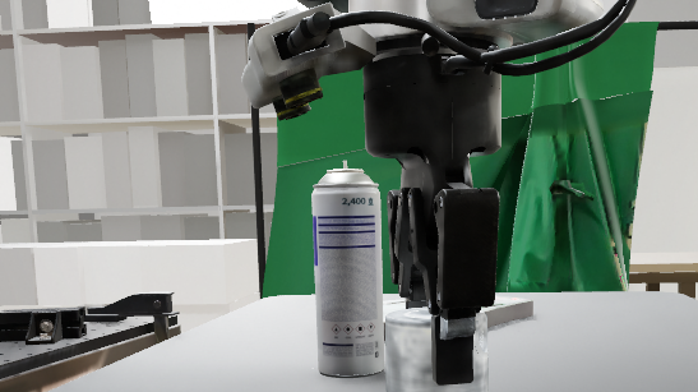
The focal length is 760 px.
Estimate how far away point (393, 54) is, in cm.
38.9
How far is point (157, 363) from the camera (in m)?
0.75
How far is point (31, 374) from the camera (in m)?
0.69
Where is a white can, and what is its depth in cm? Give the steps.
Location: (359, 316)
Opposite edges: (344, 161), (352, 377)
Apparent size = √((352 − 344)² + (377 − 161)²) = 216 px
True size ≈ 19.0 cm
Distance from the camera = focal length × true size / apparent size = 760 × 19.0 / 216 = 66.9 cm
